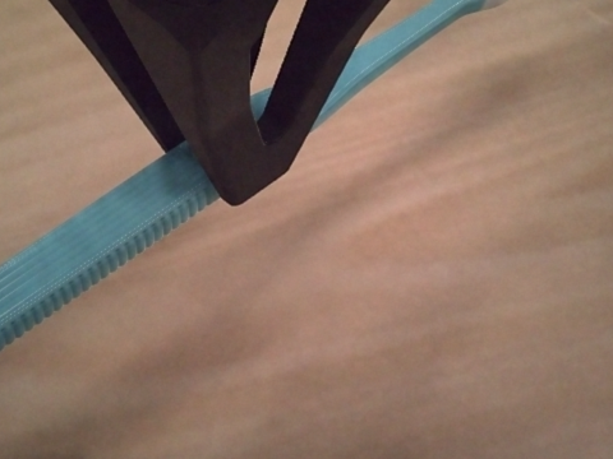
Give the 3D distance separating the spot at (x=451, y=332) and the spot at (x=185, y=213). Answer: 59 millimetres
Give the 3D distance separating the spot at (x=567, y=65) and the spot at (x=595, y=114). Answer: 16 millimetres
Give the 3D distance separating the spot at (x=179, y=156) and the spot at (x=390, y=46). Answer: 51 millimetres
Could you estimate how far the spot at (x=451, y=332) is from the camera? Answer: 298 millimetres
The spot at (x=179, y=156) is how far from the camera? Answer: 279 millimetres
